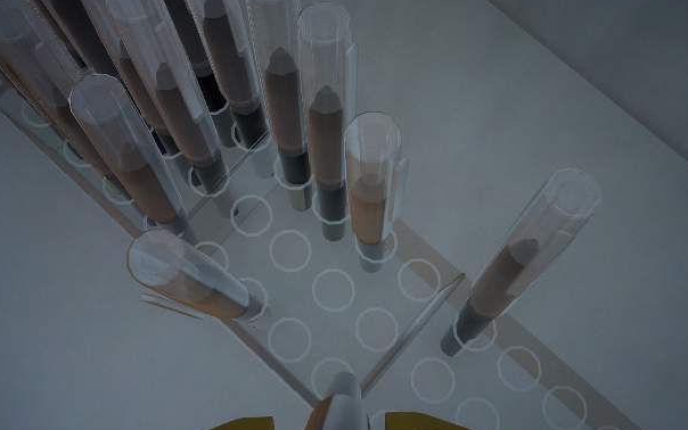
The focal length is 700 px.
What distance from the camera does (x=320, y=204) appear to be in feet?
0.72

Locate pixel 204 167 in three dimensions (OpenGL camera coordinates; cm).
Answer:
(-4.1, 1.4, -20.5)

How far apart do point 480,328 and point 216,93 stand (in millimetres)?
110

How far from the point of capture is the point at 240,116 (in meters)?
0.21

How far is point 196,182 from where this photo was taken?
0.844ft

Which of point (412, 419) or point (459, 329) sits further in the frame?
point (459, 329)

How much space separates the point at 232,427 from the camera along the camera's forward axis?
0.08 meters

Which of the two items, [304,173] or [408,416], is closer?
[408,416]

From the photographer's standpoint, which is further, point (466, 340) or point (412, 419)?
point (466, 340)

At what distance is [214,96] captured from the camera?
0.22 m

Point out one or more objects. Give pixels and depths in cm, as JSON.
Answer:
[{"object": "pen", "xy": [171, 93], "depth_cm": 15.6}]

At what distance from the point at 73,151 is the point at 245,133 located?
7.5cm

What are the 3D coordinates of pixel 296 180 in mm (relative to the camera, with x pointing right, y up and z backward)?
(-15, 11, -225)

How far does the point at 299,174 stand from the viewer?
8.69 inches

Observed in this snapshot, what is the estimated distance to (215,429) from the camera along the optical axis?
0.08 m

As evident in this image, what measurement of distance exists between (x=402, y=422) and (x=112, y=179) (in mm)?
146

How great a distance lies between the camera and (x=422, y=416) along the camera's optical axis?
86mm
